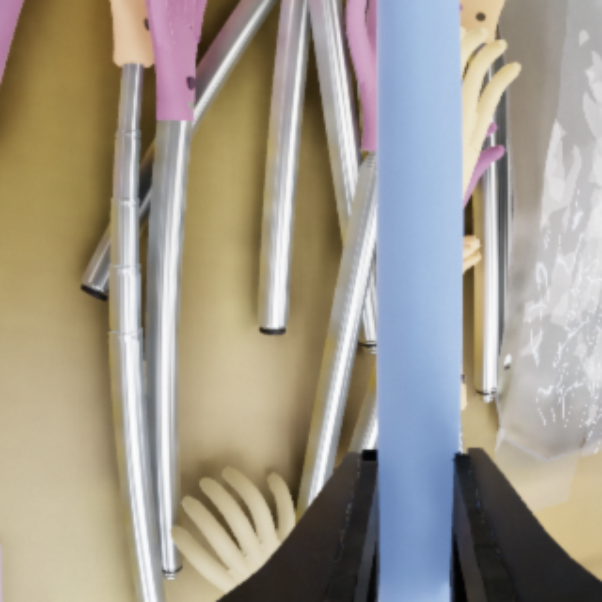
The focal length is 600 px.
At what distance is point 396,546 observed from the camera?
88 mm

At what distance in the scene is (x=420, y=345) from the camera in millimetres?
83

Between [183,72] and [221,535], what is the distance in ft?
0.429

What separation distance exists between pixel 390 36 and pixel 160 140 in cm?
8.7

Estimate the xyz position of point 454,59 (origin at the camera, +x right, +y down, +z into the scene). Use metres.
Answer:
(0.022, -0.035, 0.081)

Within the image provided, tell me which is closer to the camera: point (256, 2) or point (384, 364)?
point (384, 364)

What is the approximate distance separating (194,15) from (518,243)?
14.3 cm

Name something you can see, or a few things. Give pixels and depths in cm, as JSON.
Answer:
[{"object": "blue rod", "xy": [431, 251], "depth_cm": 8.2}]

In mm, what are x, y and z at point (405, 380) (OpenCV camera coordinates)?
(15, 11, 85)

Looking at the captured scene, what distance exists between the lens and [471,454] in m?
0.088

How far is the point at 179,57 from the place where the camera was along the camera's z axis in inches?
5.83

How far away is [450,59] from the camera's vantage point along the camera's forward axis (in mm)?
80

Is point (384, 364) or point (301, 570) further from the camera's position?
point (384, 364)

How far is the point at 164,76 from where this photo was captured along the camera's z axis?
14.6 centimetres

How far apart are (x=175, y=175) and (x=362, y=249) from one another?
0.192 ft

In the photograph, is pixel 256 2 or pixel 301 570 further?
pixel 256 2

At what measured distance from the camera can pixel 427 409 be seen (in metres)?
0.084

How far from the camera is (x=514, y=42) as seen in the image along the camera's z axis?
206 mm
